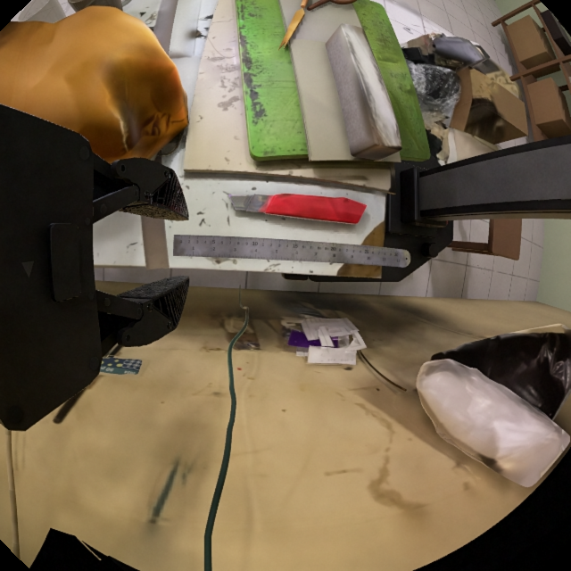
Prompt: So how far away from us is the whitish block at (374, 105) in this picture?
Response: 232 millimetres

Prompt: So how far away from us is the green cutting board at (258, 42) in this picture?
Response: 243 millimetres

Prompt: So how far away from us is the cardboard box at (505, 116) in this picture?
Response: 825 millimetres

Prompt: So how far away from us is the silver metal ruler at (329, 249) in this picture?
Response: 333 millimetres

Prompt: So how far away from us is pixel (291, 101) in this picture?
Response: 268 millimetres

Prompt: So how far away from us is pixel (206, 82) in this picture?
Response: 257 millimetres

